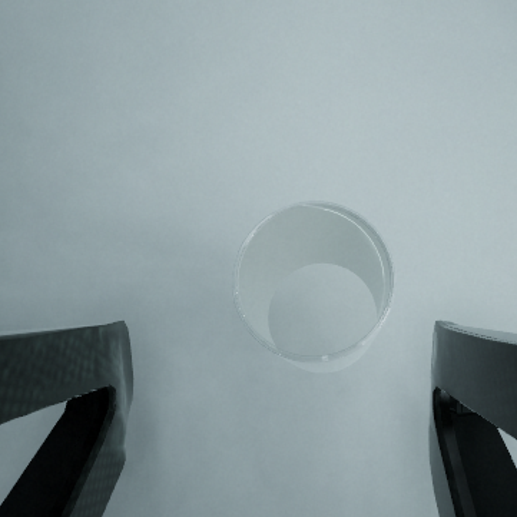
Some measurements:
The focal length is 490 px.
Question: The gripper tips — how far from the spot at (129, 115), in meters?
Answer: 0.078 m

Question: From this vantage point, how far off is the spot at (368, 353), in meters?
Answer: 0.104 m

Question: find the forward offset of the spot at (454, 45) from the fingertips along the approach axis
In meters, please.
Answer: 0.061 m

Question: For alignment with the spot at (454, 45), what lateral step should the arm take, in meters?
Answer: right by 0.042 m

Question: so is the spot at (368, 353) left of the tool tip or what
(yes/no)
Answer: no

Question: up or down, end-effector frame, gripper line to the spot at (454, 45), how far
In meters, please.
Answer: up by 0.058 m

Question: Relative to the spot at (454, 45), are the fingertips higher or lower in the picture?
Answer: lower

